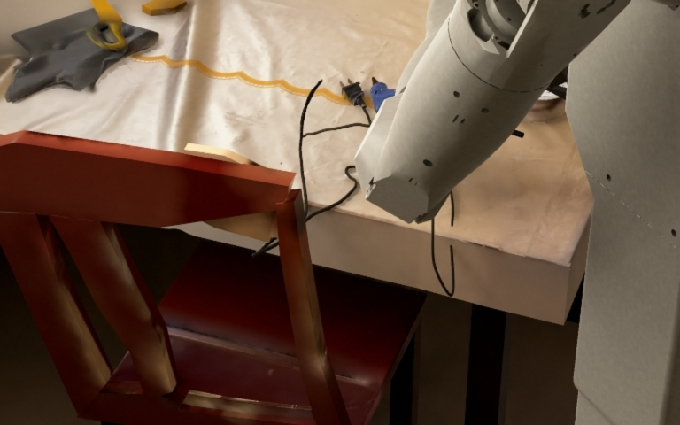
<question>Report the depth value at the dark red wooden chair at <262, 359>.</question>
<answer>Roughly 2.79 metres.</answer>
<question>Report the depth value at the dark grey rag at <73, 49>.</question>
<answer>Roughly 2.88 metres.</answer>
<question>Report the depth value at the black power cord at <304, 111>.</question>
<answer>Roughly 2.67 metres.</answer>
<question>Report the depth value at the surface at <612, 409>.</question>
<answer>Roughly 2.16 metres.</answer>
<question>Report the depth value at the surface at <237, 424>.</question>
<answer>Roughly 2.60 metres.</answer>
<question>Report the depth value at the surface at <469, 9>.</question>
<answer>Roughly 1.77 metres.</answer>
